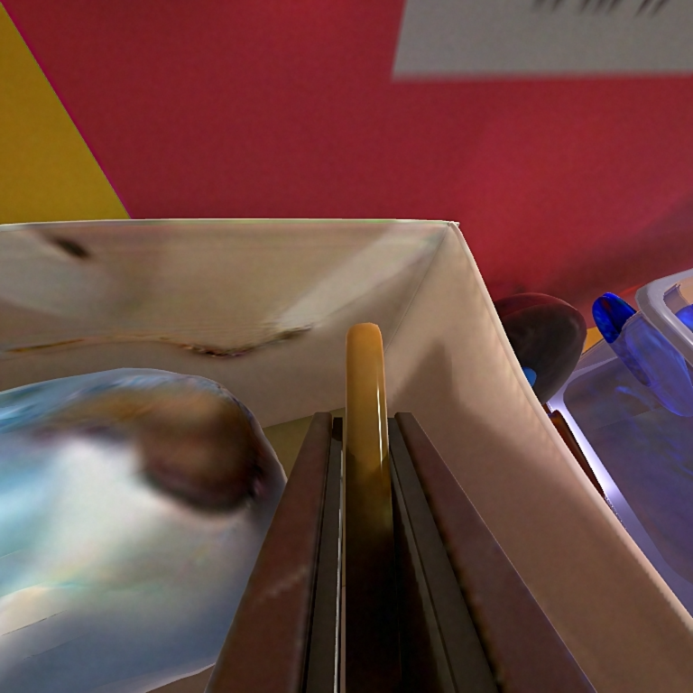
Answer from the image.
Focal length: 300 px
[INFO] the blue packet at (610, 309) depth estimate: 0.219 m
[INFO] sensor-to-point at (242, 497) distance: 0.085 m
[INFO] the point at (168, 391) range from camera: 0.095 m
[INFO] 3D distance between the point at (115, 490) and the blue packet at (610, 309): 0.294 m
